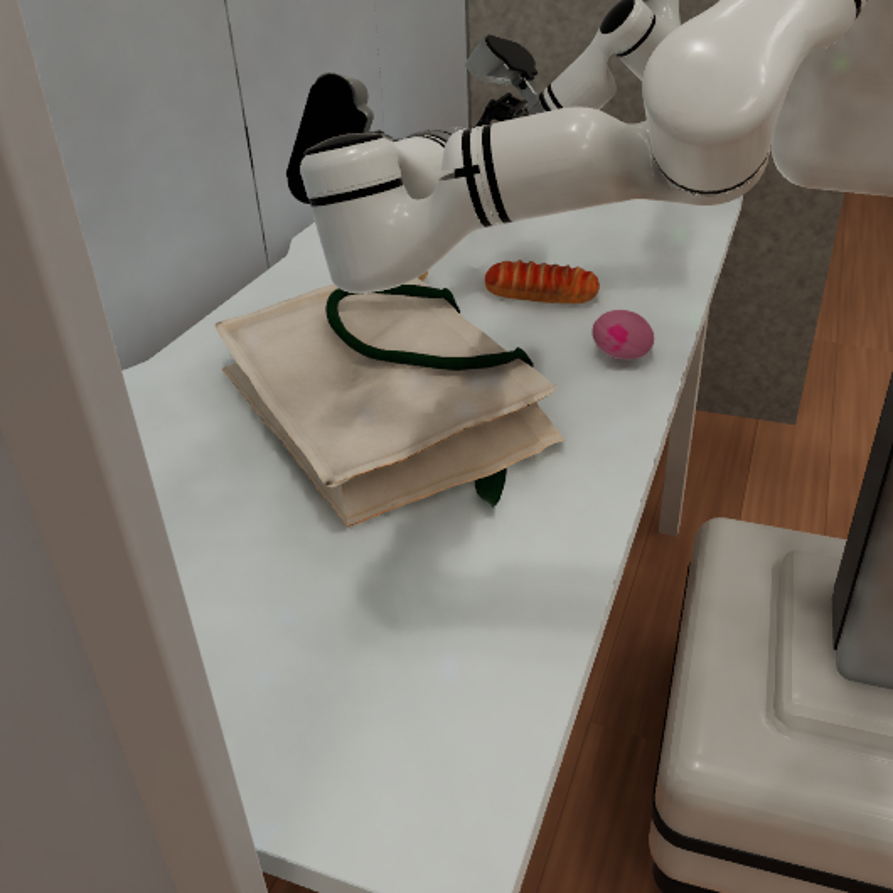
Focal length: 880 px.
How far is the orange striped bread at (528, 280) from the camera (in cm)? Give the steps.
Real size ≈ 14.6 cm
Edges: (485, 276), (599, 288)
Size in the image = √((599 - 485)² + (288 - 276)²) = 115 px
Depth = focal length × real size / size in the image = 880 × 14.6 / 115 = 111.7 cm
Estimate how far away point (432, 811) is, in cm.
54.6
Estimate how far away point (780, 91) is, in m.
0.43
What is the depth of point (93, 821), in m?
0.46
